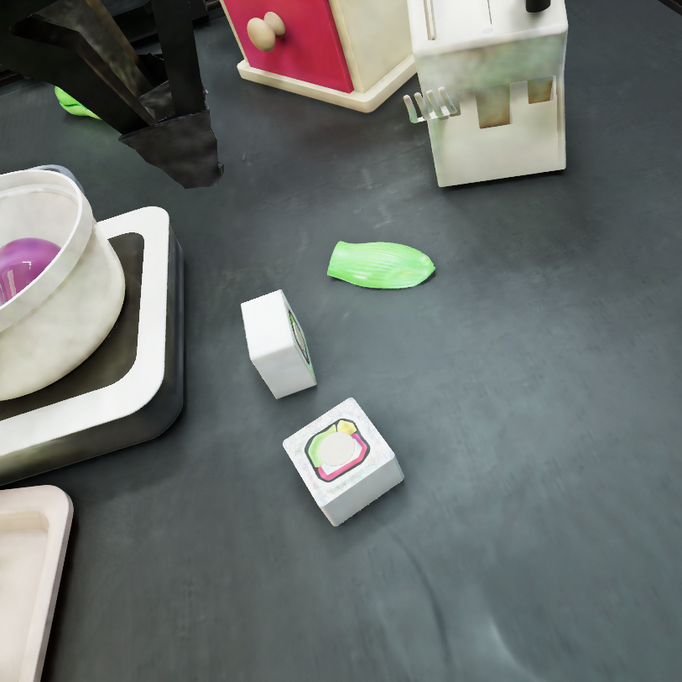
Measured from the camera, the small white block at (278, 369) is 304 millimetres away.
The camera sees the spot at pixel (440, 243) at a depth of 357 millimetres.
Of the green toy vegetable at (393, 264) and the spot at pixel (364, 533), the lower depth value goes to the spot at pixel (364, 533).
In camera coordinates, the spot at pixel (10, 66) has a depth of 171 millimetres.
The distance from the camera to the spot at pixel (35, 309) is 286 millimetres.
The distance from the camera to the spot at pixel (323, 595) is 258 millimetres.
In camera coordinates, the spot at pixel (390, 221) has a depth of 380 millimetres.
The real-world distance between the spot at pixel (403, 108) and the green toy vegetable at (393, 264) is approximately 162 millimetres.
